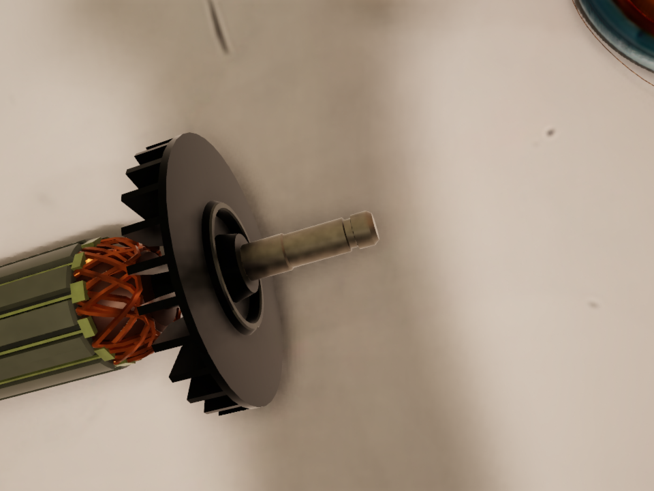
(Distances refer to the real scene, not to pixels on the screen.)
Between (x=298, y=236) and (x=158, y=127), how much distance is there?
7.2 cm

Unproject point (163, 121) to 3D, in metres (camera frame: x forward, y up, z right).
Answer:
(0.169, 0.036, -0.047)

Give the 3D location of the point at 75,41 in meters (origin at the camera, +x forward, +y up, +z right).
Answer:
(0.177, 0.062, -0.077)

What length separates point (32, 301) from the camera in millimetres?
118

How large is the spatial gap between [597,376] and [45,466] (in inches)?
5.44

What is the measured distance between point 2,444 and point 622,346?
157 mm

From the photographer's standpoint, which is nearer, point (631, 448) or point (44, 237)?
point (631, 448)

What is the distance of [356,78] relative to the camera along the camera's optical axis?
16.9 centimetres

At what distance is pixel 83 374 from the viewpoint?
12.4cm

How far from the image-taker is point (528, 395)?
145 millimetres

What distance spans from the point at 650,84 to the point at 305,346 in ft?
0.376

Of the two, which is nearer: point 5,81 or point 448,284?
point 448,284

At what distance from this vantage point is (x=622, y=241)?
15.3 centimetres

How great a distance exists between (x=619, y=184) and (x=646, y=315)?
34mm

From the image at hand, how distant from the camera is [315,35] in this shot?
0.568ft

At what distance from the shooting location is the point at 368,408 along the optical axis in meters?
0.146

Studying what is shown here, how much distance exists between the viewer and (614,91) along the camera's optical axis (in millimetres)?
164

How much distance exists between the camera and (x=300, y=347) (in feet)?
0.495

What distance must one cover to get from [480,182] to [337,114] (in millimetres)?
43

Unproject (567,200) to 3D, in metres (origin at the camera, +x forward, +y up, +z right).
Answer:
(0.157, 0.012, 0.062)
